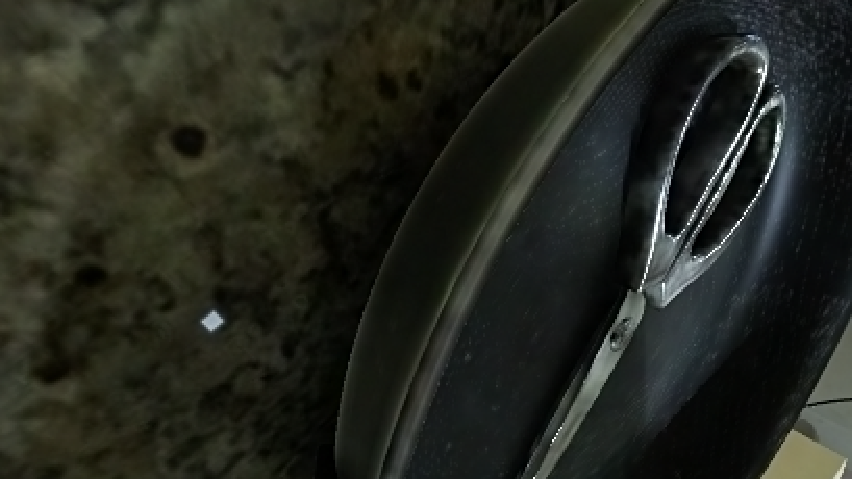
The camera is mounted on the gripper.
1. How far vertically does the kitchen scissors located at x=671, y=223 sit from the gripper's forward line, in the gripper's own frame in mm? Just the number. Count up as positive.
+40
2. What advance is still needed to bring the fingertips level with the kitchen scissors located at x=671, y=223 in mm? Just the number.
68
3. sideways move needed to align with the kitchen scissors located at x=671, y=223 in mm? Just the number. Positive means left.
-111
